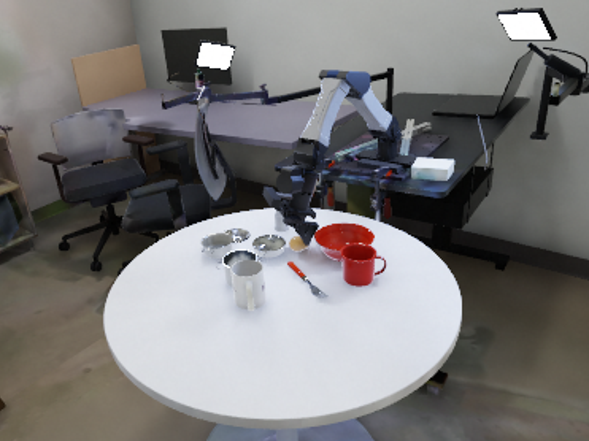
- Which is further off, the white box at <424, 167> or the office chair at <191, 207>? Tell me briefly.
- The office chair, by depth.
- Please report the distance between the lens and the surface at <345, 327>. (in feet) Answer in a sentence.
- Its depth is about 3.8 feet.
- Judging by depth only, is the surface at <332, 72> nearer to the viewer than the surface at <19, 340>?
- Yep.
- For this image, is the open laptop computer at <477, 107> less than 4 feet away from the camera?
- Nope.
